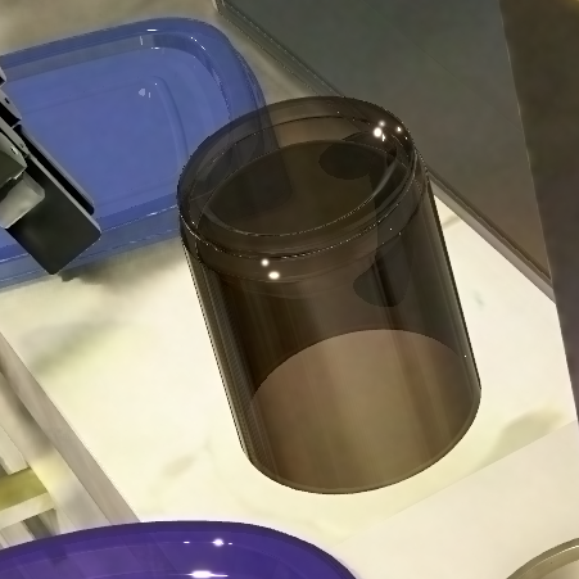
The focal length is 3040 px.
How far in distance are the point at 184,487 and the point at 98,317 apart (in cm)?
8.7

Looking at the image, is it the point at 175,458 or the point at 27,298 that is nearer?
the point at 175,458

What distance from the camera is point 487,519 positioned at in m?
0.83

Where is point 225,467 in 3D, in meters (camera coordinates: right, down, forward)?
(-0.018, 0.051, 0.872)

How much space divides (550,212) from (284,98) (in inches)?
20.41

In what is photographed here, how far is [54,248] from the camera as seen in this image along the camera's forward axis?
3.098 ft

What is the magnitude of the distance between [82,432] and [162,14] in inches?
8.29

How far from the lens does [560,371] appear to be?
0.87m

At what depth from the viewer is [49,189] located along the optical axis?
93.4 centimetres

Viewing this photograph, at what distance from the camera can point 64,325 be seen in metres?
0.94

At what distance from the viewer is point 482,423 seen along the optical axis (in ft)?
2.83

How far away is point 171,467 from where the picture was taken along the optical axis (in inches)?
34.51

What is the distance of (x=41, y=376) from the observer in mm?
920

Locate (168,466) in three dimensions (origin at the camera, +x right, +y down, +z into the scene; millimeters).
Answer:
(-35, 51, 877)

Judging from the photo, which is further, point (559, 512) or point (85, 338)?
point (85, 338)

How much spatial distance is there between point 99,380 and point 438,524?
13.1cm

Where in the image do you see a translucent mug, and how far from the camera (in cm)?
(328,195), 81.3 cm
